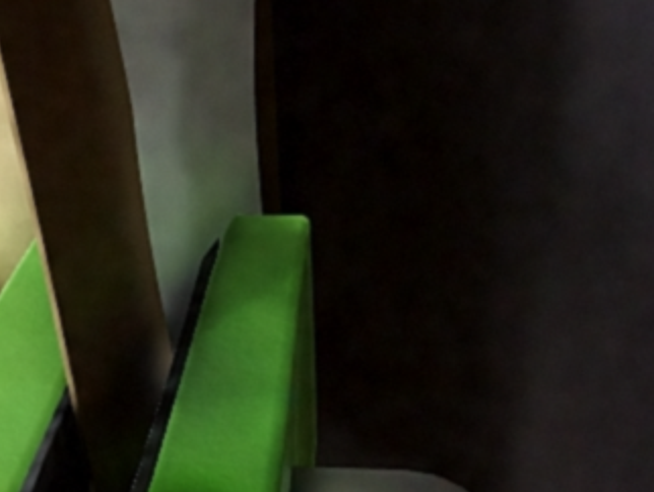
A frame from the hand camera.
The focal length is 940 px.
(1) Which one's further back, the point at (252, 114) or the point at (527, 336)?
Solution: The point at (527, 336)
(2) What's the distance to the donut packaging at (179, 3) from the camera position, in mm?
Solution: 60 millimetres
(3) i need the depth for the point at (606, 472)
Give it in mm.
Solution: 103 millimetres
